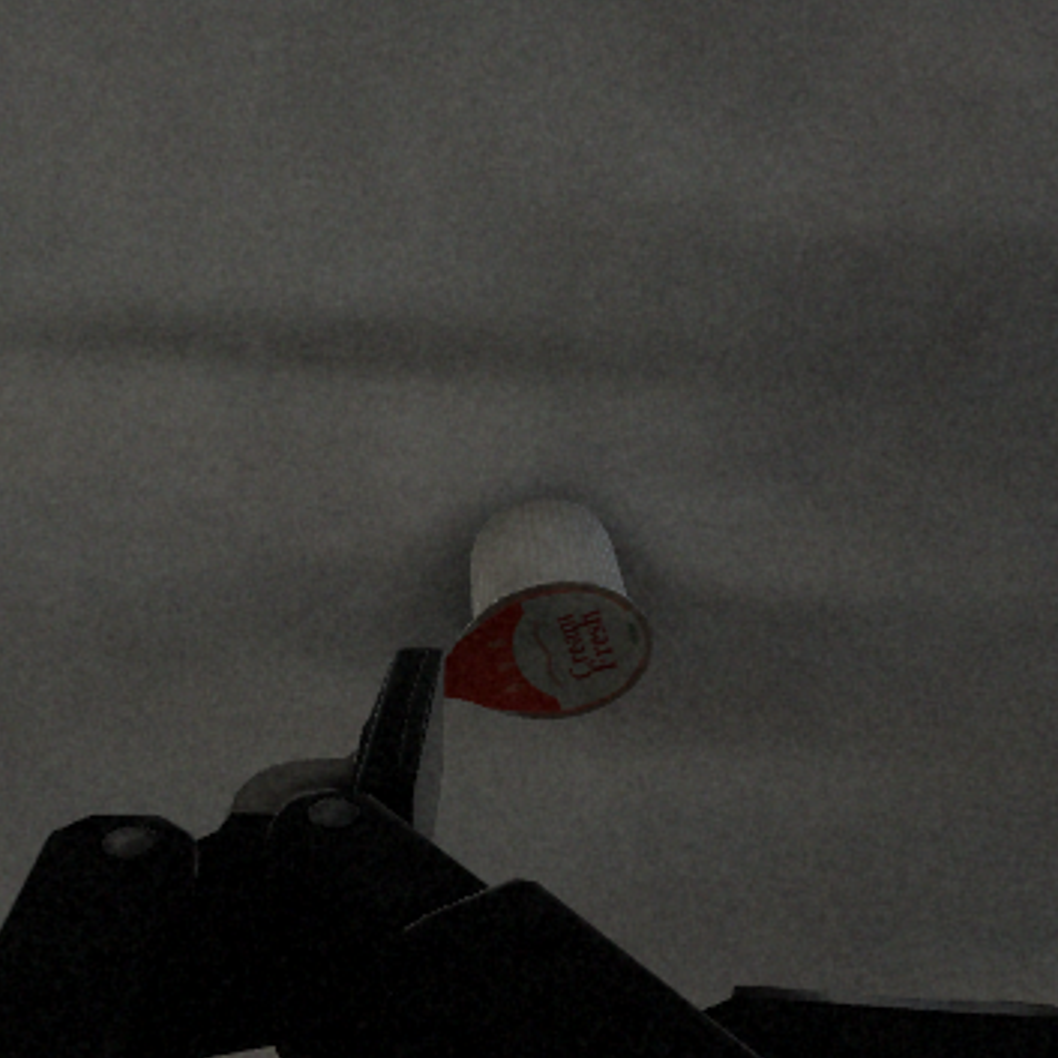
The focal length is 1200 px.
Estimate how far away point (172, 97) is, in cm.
17.6
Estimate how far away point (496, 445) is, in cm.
22.0
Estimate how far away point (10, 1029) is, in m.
0.085
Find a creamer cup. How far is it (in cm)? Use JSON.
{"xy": [582, 636], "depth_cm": 21.3}
